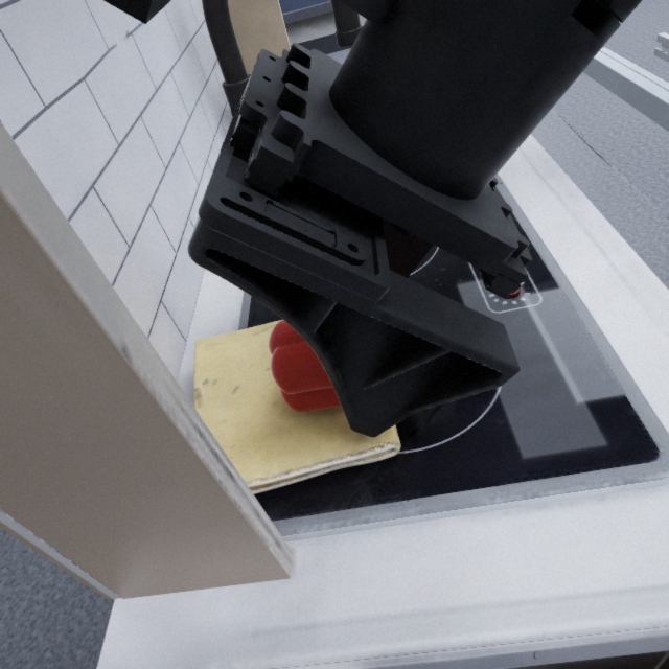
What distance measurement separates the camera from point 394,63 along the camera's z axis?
0.124 metres

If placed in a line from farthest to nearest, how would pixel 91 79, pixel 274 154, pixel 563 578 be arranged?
pixel 91 79 > pixel 563 578 > pixel 274 154

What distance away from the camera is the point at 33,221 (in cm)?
8.7

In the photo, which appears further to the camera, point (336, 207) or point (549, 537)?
point (549, 537)

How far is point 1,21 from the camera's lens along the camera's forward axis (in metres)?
0.202

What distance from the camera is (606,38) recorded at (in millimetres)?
121

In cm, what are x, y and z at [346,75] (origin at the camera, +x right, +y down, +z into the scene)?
(0.3, -7.2, 13.7)

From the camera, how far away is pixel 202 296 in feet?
1.160

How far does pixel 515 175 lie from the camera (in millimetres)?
378

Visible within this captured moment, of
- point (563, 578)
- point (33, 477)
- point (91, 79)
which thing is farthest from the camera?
point (91, 79)

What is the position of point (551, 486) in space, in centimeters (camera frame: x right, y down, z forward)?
(8.5, 6.0, 19.6)

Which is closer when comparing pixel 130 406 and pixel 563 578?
pixel 130 406

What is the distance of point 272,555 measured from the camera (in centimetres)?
18.1

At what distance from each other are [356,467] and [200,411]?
8.8 cm

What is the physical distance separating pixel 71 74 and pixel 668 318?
1.052 ft

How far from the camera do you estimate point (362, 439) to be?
0.219 meters

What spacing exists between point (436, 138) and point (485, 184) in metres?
0.028

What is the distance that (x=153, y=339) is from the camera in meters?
0.277

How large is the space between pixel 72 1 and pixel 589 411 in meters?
0.327

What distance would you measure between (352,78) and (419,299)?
0.063 metres

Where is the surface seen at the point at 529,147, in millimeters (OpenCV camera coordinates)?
(158, -152, 404)

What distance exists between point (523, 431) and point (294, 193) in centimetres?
14.6
